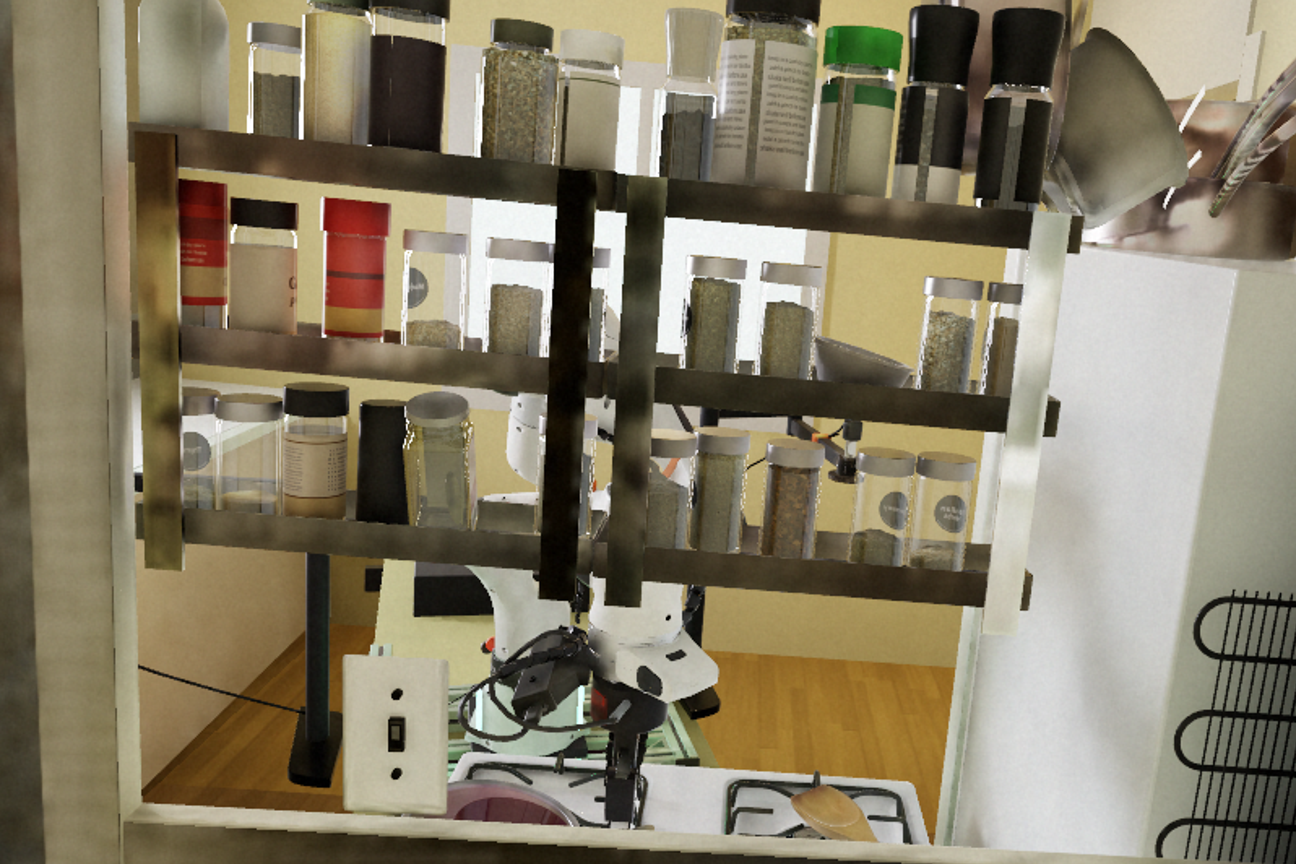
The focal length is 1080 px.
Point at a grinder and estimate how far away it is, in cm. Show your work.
Location: (947, 26)
Opposite edges: (901, 99), (967, 106)
Apparent span = sqrt((967 - 901)**2 + (106 - 99)**2) = 66 px
Real span ~ 4.5 cm
Distance = focal length * real span / apparent span = 1080 * 4.5 / 66 = 73.6 cm
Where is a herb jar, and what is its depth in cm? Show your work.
Location: (523, 335)
Opposite edges: (512, 353), (517, 238)
Apparent span = sqrt((517 - 512)**2 + (353 - 238)**2) = 115 px
Real span ~ 7.6 cm
Distance = focal length * real span / apparent span = 1080 * 7.6 / 115 = 71.4 cm
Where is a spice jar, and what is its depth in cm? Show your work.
Location: (421, 39)
Opposite edges: (370, 61), (446, 66)
Apparent span = sqrt((446 - 370)**2 + (66 - 61)**2) = 76 px
Real span ~ 4.7 cm
Distance = focal length * real span / apparent span = 1080 * 4.7 / 76 = 66.8 cm
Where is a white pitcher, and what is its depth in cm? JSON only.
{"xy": [189, 88], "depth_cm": 68.9}
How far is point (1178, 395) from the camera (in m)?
0.868
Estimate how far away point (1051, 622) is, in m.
1.168
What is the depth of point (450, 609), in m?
2.247
